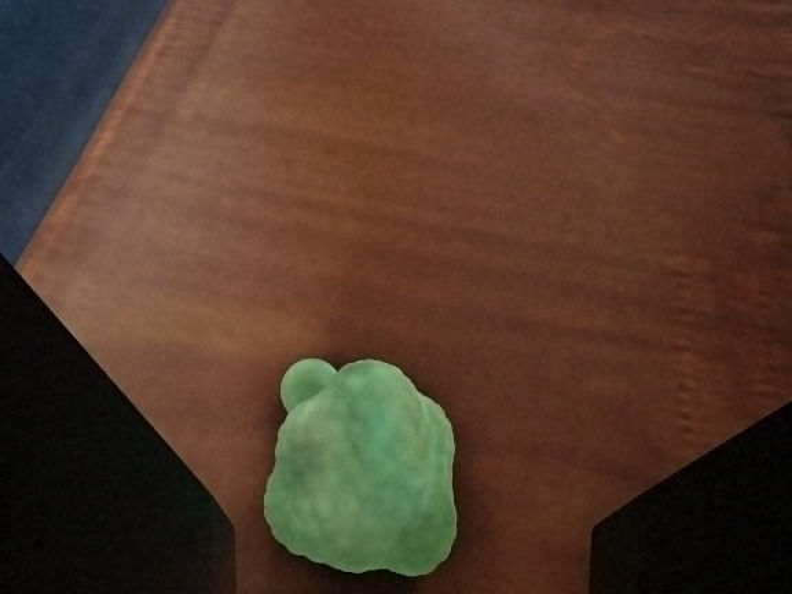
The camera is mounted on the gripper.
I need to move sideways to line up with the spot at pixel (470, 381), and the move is 16 millimetres right.
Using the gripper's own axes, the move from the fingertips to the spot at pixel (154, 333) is 52 millimetres left, 25 millimetres up and 43 millimetres forward.
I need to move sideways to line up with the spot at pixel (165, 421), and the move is 46 millimetres left.
